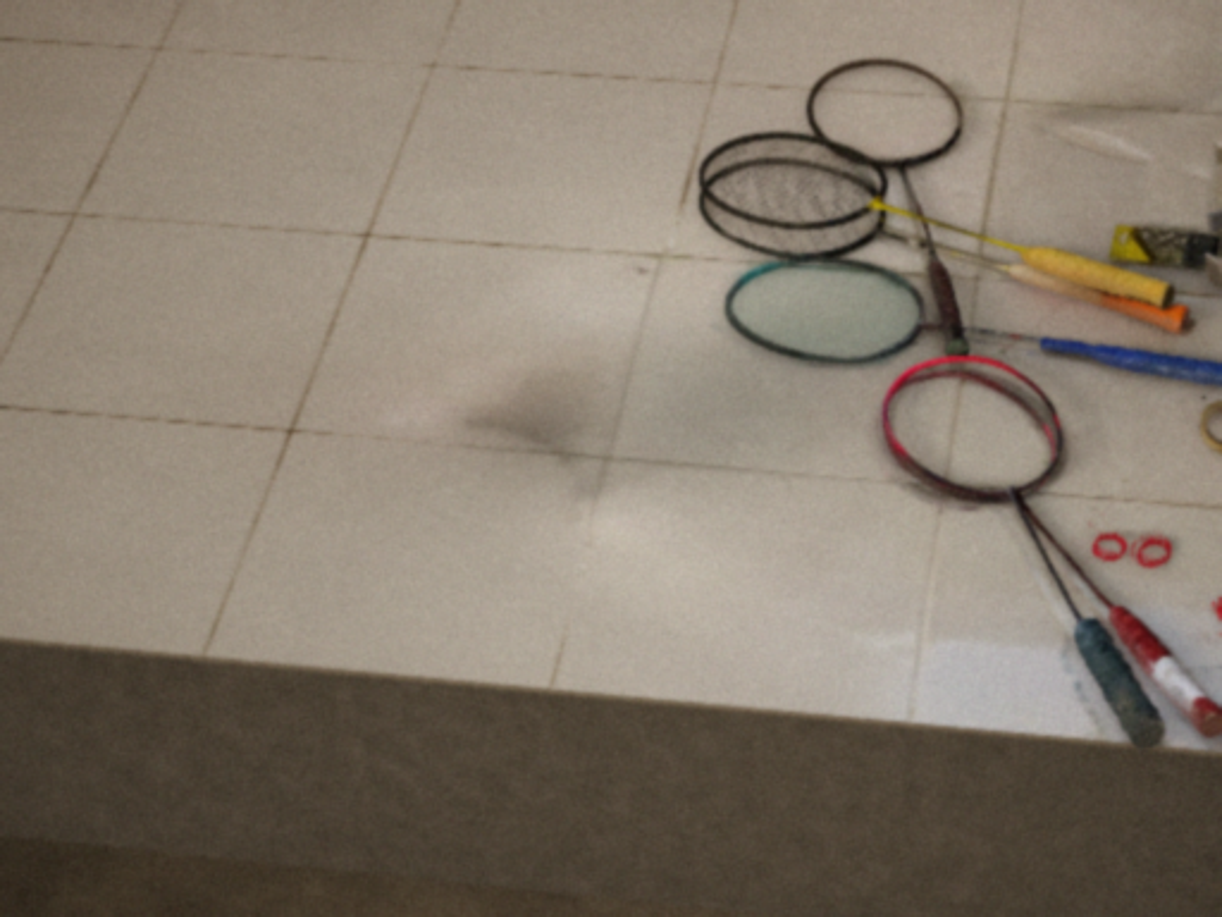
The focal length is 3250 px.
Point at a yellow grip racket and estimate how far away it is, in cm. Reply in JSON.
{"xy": [1103, 273], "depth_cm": 399.5}
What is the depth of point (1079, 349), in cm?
394.0
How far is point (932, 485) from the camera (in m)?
3.784
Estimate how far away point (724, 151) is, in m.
4.299
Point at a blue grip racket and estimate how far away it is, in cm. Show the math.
Pixel: (762, 302)
Edges: (725, 310), (925, 310)
Apparent size = 925 − 725 = 200 px
Actual size ≈ 24.8 cm
Distance = focal length × actual size ÷ apparent size = 3250 × 24.8 ÷ 200 = 403.0 cm
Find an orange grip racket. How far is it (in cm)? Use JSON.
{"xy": [1144, 311], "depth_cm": 399.8}
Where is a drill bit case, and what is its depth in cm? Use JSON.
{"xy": [1185, 249], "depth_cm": 409.4}
